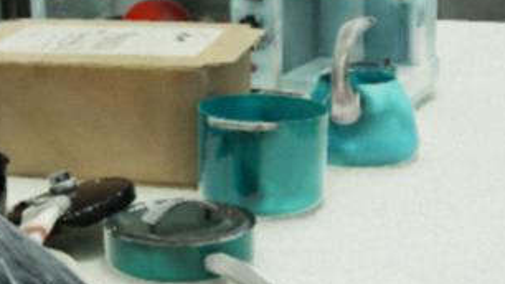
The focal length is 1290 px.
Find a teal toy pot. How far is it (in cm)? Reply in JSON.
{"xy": [245, 157], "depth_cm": 103.6}
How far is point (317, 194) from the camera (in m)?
1.067
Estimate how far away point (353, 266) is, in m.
0.939
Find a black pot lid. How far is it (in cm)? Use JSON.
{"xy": [73, 215], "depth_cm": 94.6}
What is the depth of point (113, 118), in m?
1.138
